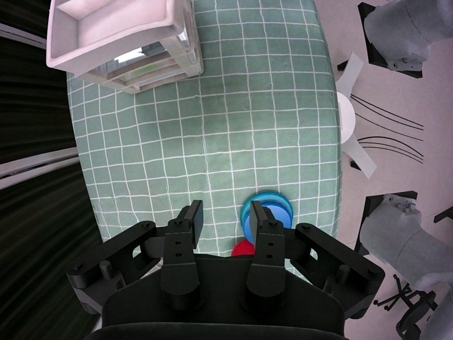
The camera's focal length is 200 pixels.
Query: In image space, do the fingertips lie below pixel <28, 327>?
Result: no
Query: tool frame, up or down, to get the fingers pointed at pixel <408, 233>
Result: down
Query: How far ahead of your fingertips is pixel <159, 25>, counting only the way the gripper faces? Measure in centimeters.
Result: 4.2 cm
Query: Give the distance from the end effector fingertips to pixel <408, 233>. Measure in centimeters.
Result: 41.9 cm
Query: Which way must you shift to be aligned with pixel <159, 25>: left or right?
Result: left
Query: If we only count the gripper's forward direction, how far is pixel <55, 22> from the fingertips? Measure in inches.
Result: 0.8 in
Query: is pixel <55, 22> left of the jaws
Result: yes
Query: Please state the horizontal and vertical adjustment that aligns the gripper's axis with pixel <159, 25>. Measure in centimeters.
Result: 6.7 cm to the left; 17.2 cm up
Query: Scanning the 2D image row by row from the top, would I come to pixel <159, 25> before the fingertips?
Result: yes
